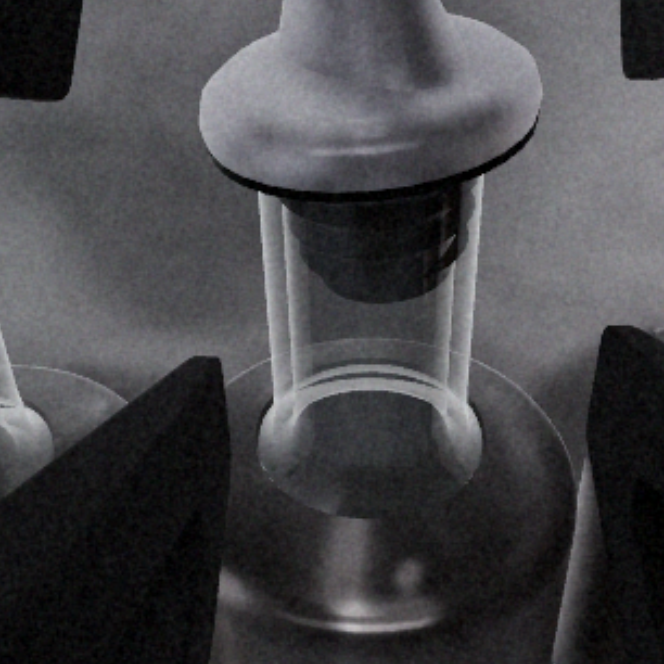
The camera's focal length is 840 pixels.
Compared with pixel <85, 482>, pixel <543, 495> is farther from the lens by 0.05 m.
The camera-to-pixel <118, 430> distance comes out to 0.06 m.
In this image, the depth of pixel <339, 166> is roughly 0.07 m.
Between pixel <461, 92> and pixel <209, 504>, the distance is 0.04 m.
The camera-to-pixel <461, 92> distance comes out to 0.07 m.
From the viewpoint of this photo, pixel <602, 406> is 0.08 m away.
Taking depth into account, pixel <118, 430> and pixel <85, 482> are 0.01 m apart.
